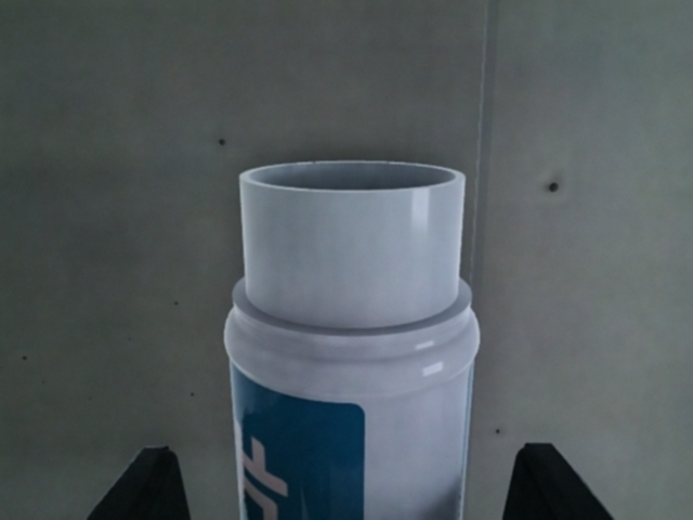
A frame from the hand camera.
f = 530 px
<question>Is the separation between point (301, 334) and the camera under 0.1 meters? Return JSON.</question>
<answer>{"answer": true}</answer>
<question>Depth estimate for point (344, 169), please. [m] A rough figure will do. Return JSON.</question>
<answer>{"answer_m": 0.09}</answer>
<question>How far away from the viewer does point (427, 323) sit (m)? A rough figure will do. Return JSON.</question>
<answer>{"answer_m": 0.07}</answer>
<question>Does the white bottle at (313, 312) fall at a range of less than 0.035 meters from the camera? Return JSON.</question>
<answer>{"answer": false}</answer>
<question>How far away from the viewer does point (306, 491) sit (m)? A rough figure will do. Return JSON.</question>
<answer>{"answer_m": 0.07}</answer>
